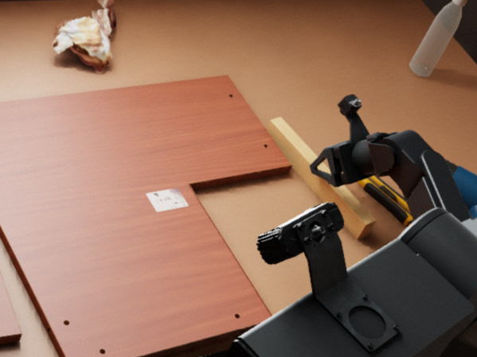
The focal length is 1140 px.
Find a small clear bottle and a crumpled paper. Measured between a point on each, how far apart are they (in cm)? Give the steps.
Small clear bottle: at (428, 57), depth: about 229.4 cm
Crumpled paper: at (90, 48), depth: about 197.4 cm
Offset in the image plane: about 63.8 cm
Depth offset = 229.4 - 197.4 = 32.0 cm
Total distance = sqrt(offset in the image plane^2 + depth offset^2) = sqrt(63.8^2 + 32.0^2) = 71.4 cm
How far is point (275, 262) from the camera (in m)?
1.114
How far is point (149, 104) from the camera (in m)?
1.955
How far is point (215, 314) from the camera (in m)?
1.665
